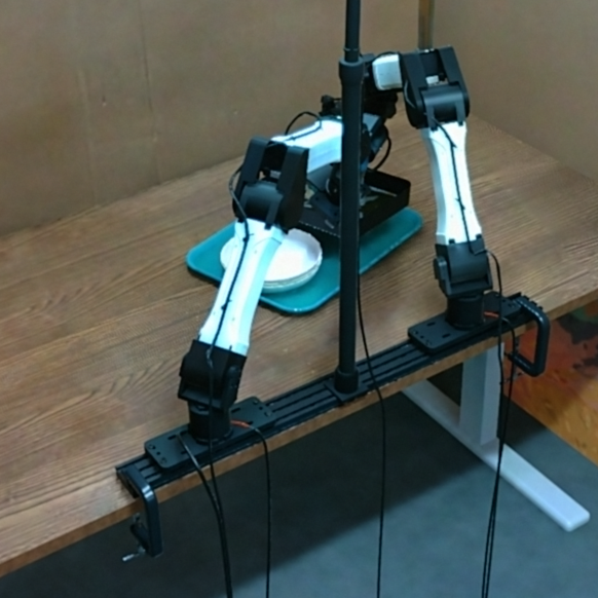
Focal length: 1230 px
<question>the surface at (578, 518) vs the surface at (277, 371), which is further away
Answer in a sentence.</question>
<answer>Of the two, the surface at (578, 518) and the surface at (277, 371), the farther is the surface at (578, 518).</answer>
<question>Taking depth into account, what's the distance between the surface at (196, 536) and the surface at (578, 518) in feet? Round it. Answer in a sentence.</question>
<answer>The segment joining the surface at (196, 536) and the surface at (578, 518) has a length of 3 ft.</answer>
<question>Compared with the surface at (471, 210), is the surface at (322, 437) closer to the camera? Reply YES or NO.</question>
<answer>NO</answer>
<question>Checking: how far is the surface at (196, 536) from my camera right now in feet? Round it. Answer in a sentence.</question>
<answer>The surface at (196, 536) appears at a camera distance of 9 ft.</answer>
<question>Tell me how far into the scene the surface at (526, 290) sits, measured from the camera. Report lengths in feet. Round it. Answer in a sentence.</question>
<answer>In this image, the depth of the surface at (526, 290) is roughly 7 ft.</answer>
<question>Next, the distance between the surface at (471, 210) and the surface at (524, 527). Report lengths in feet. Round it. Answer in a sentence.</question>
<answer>Measured point to point, the surface at (471, 210) and the surface at (524, 527) are 3 ft apart.</answer>
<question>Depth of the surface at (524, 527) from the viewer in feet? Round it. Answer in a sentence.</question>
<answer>The range from the camera to the surface at (524, 527) is 9 ft.</answer>
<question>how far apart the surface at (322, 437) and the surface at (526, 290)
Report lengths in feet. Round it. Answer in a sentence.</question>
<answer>Measured point to point, the surface at (322, 437) and the surface at (526, 290) are 3 ft apart.</answer>
